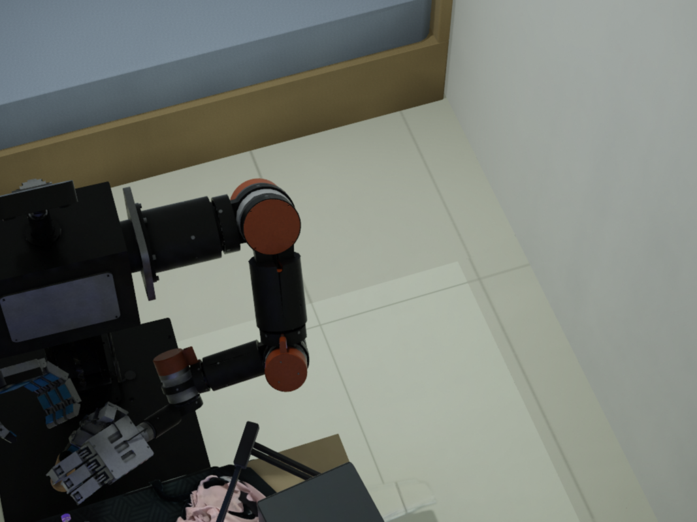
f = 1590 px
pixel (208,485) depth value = 3.51 m
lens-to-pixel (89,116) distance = 4.63 m
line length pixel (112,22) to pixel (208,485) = 1.68 m
